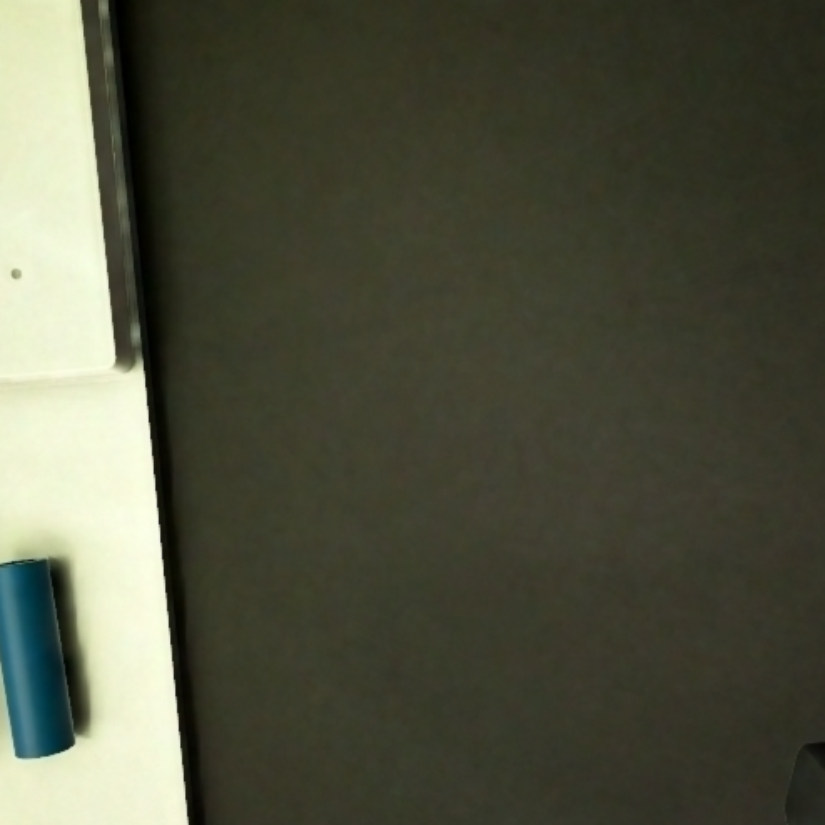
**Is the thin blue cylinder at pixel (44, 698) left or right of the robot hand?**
left

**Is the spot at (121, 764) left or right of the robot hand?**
left

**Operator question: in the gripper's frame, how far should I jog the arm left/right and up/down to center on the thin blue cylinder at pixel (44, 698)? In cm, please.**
left: 8.8, down: 7.5

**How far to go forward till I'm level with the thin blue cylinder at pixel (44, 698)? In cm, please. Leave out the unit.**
11.3

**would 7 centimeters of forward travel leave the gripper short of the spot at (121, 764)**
Yes

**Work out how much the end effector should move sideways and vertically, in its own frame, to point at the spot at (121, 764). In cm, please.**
left: 7.3, down: 9.9

